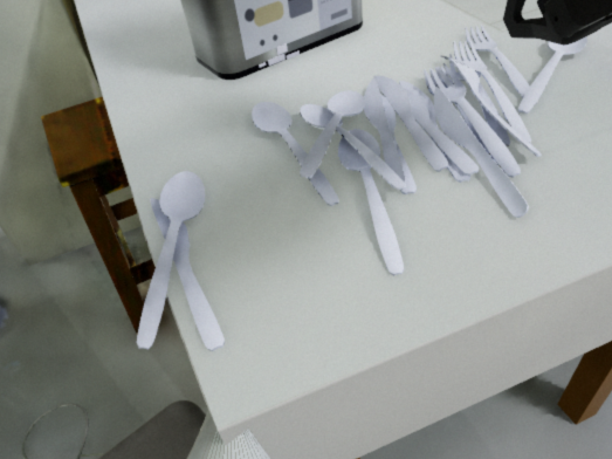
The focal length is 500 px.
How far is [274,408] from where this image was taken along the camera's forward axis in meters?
0.25

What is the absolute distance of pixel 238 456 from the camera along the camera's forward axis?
25.3 centimetres

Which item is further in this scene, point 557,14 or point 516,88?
point 516,88

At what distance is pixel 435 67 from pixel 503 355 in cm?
27.3

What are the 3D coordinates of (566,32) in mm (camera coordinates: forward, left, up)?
(246, -123, 92)

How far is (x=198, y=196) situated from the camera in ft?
1.24

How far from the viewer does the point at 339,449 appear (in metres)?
0.32

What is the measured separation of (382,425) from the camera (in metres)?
0.32

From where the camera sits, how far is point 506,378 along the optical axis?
1.172 feet

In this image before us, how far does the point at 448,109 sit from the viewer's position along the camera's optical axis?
1.342 feet

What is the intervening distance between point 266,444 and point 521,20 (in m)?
0.30

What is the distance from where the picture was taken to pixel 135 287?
3.701 ft

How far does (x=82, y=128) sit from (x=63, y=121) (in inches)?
2.45

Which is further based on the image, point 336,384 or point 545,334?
point 545,334

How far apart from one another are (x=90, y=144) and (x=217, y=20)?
632 mm

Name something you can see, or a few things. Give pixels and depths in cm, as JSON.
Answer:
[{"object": "white plastic spoon", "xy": [180, 209], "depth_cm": 36.8}, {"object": "white plastic fork", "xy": [473, 84], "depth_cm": 42.5}]

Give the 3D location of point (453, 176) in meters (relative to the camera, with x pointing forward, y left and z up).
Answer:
(0.364, -0.105, 0.037)

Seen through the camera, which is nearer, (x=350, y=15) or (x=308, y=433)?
(x=308, y=433)
